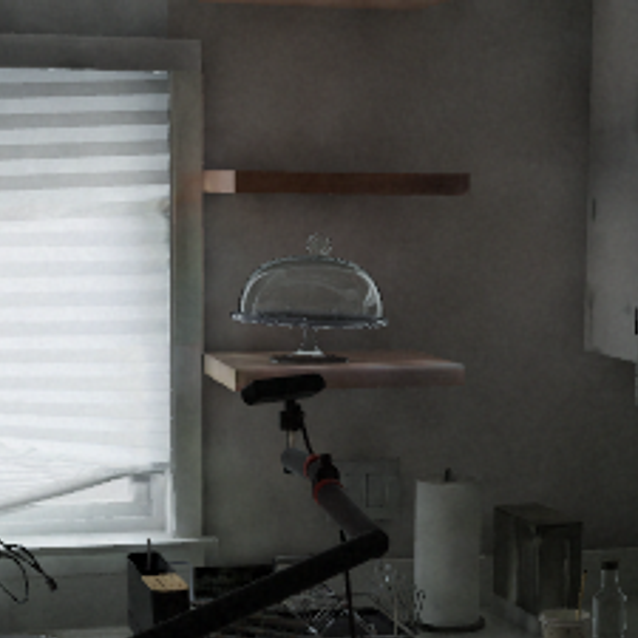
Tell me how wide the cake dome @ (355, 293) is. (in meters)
0.23
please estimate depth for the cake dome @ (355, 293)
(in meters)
3.19
